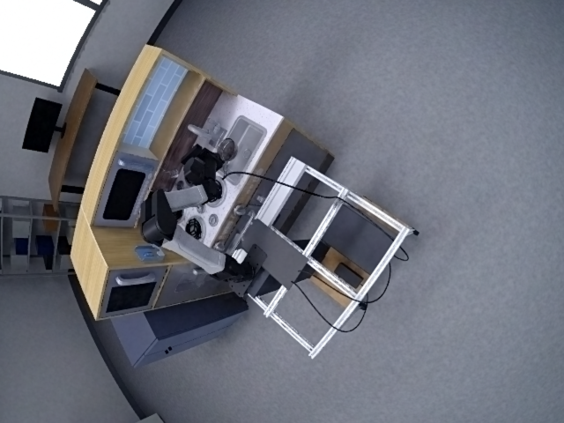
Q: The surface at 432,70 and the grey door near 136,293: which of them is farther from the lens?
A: surface at 432,70
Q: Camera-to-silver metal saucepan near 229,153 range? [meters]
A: 1.07
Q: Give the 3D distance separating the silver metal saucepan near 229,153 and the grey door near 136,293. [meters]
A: 0.68
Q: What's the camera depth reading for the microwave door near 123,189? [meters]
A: 0.90
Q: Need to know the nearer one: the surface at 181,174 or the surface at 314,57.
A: surface at 181,174
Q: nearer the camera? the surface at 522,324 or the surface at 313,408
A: surface at 522,324
